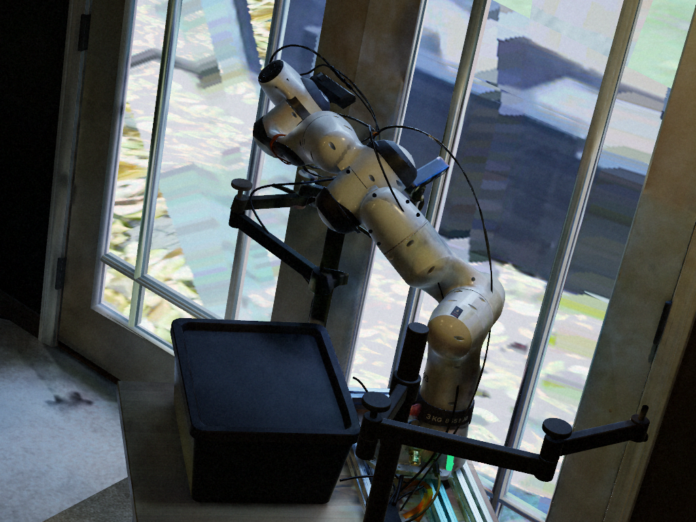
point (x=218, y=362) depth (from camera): 3.1 m
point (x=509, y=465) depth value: 2.5 m
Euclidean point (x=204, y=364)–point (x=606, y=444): 0.9 m
